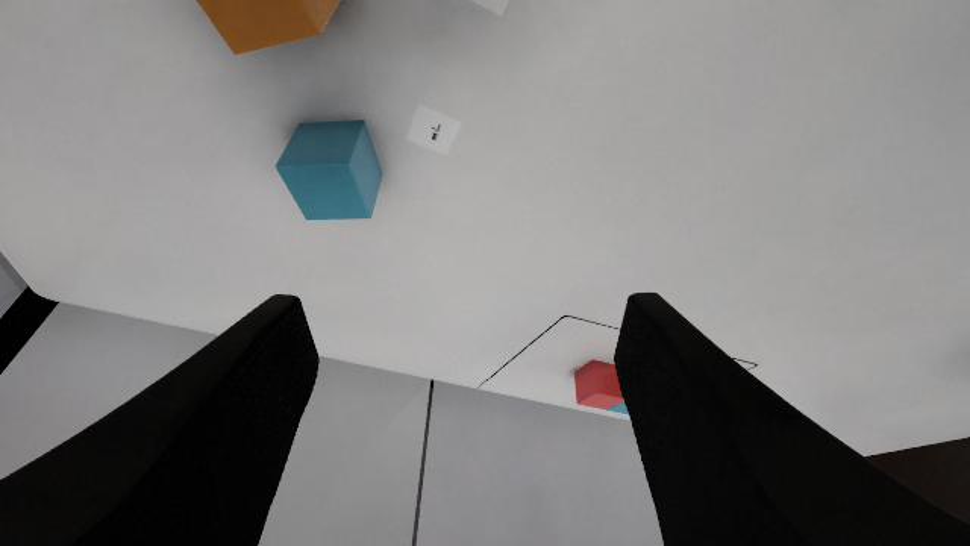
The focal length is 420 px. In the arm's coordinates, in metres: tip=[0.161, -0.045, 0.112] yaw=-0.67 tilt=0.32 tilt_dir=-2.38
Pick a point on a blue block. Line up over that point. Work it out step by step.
Blue block: pixel (323, 185)
Spot straight below the gripper: (491, 21)
Offset right in the image ≈ -0.089 m
Offset up in the image ≈ -0.068 m
Image right, in the arm's axes = (cos(yaw), sin(yaw)) = (cos(-0.67), sin(-0.67)) = (0.784, -0.621)
Image up, in the arm's axes = (-sin(yaw), cos(yaw)) = (0.621, 0.784)
Move = offset right * image right + offset up * image up = -0.089 * (0.784, -0.621) + (-0.068) * (0.621, 0.784) = (-0.112, 0.002) m
Target = tip + move = (0.161, -0.045) + (-0.112, 0.002) = (0.049, -0.043) m
Distance to move = sqrt((-0.112)^2 + 0.002^2) = 0.112 m
Lined up before moving (within 0.02 m)? 0.112 >= 0.02, so no
